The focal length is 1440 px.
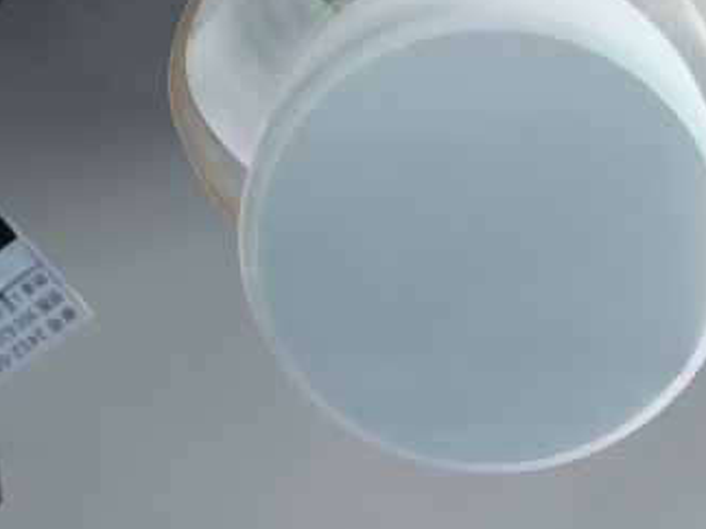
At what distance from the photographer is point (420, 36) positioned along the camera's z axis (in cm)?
9.9

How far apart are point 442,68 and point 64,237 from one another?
8.68 inches

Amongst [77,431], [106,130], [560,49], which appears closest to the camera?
[560,49]

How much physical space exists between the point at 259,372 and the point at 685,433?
0.312 ft

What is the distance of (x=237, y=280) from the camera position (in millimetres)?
310

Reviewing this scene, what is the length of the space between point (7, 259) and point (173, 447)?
0.06 m

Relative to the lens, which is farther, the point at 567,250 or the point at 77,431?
the point at 77,431

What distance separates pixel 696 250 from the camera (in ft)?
0.34

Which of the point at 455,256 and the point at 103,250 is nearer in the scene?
the point at 455,256

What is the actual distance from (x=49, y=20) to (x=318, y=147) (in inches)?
7.97

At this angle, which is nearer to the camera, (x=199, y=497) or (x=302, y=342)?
(x=302, y=342)

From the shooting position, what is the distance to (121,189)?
0.30 meters

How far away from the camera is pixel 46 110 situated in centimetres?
29.9

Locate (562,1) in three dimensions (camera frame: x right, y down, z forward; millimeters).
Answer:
(15, -19, 101)

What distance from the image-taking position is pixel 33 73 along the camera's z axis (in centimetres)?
29.6

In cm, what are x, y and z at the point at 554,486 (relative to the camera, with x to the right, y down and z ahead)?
(4.5, 5.0, 32.2)

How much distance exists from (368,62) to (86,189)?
8.38 inches

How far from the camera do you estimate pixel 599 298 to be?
0.344ft

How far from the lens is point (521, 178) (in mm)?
102

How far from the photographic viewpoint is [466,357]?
0.11 meters

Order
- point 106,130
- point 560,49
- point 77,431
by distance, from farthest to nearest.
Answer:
1. point 77,431
2. point 106,130
3. point 560,49

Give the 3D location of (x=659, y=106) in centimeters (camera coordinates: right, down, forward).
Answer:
(2.1, -1.1, 9.9)

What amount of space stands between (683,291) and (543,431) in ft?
0.05
